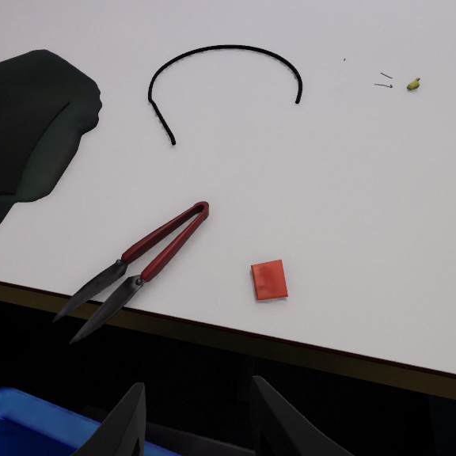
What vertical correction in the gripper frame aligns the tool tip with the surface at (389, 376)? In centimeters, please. down by 4.2
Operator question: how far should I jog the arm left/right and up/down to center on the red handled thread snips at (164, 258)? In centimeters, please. left by 1.6 and up by 1.0
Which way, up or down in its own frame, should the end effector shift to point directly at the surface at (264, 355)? down
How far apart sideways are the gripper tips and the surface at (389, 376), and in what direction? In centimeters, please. right by 10.2
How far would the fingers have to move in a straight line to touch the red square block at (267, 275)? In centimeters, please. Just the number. 9.2
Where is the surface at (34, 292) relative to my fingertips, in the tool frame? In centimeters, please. left by 9.3, down by 1.3 and forward by 9.3
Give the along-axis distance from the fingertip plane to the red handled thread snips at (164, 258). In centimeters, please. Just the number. 9.1
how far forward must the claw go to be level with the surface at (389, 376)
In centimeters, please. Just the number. 5.8
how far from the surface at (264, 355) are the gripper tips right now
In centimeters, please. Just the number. 10.1
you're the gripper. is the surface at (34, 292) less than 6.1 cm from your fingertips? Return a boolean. False
